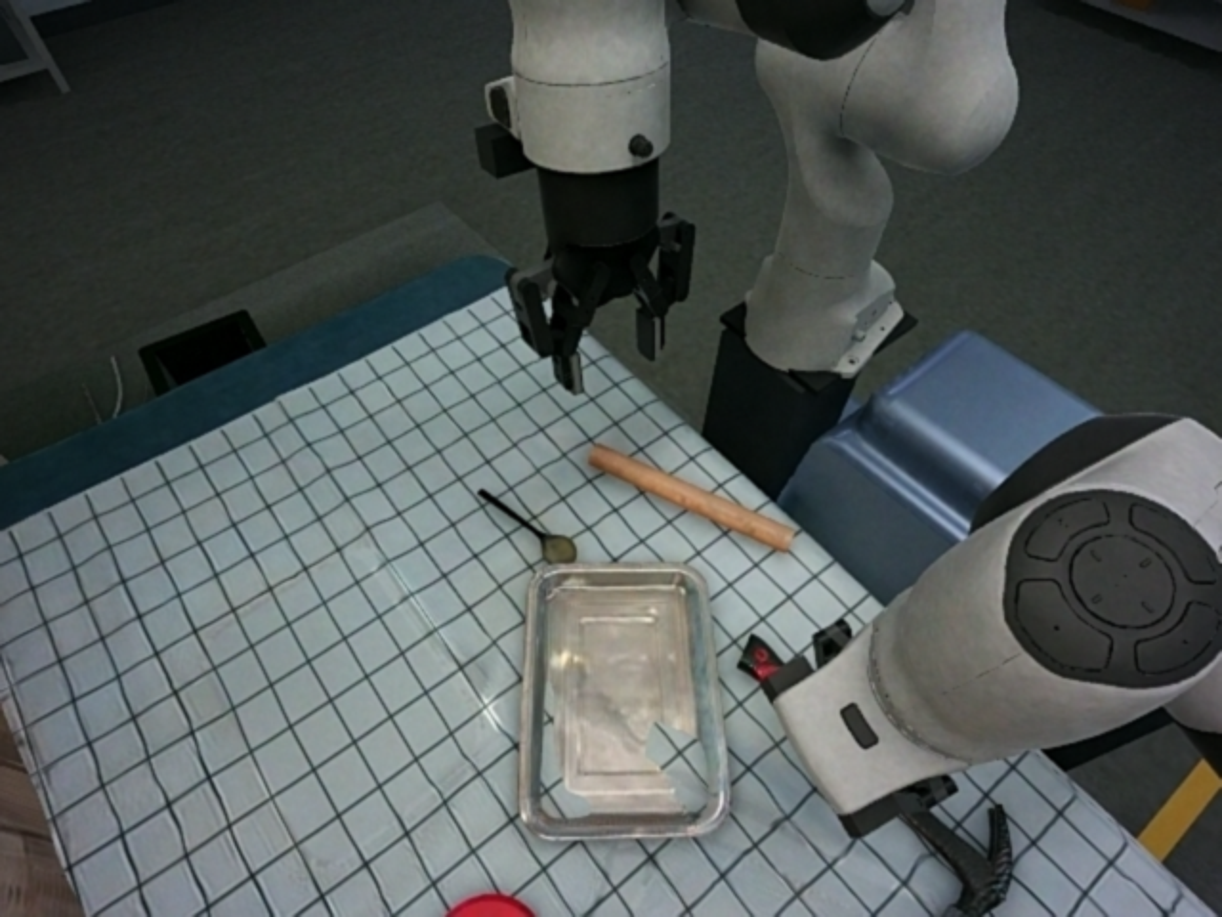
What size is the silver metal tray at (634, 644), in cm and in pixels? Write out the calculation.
Physical size ~ 24.7 cm
Opposite edges: (619, 563), (626, 838)
Apparent size = sqrt((626 - 619)**2 + (838 - 563)**2) = 275 px
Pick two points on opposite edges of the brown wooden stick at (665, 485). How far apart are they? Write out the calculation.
Physical size ~ 23.4 cm
Opposite edges: (591, 452), (790, 541)
Apparent size = sqrt((790 - 591)**2 + (541 - 452)**2) = 218 px
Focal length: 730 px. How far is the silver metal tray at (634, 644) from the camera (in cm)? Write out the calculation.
Distance = focal length * physical size / apparent size = 730 * 24.7 / 275 = 65.6 cm
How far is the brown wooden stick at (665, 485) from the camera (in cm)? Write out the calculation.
Distance = focal length * physical size / apparent size = 730 * 23.4 / 218 = 78.4 cm
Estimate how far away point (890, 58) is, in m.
0.63
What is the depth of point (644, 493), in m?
0.81
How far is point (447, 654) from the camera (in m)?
0.70
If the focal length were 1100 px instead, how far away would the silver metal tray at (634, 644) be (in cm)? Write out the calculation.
Distance = focal length * physical size / apparent size = 1100 * 24.7 / 275 = 98.8 cm
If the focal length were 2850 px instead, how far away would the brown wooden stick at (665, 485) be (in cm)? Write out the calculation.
Distance = focal length * physical size / apparent size = 2850 * 23.4 / 218 = 305.9 cm
